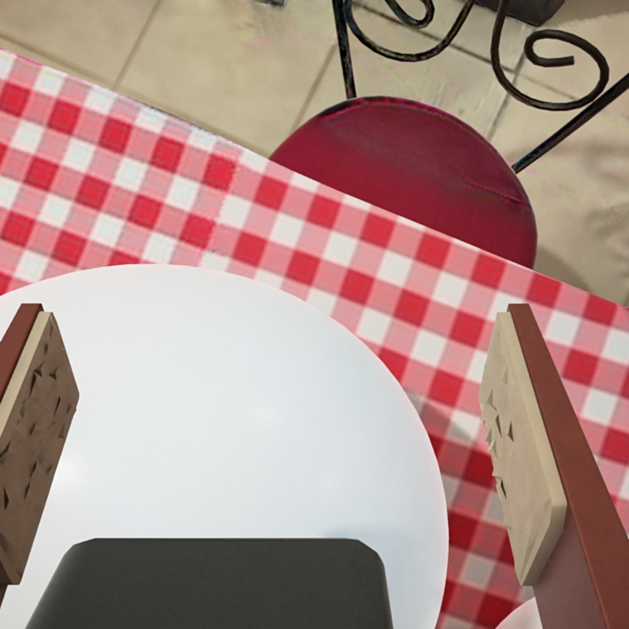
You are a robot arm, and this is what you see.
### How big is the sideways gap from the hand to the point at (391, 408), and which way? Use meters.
Right 0.035 m.

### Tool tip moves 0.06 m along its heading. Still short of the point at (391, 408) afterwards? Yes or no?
Yes.

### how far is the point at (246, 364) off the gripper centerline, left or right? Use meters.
Left 0.015 m.

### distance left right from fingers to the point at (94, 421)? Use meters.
Left 0.058 m.

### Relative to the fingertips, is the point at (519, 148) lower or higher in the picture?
Higher.

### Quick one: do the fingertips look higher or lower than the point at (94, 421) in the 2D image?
Higher.

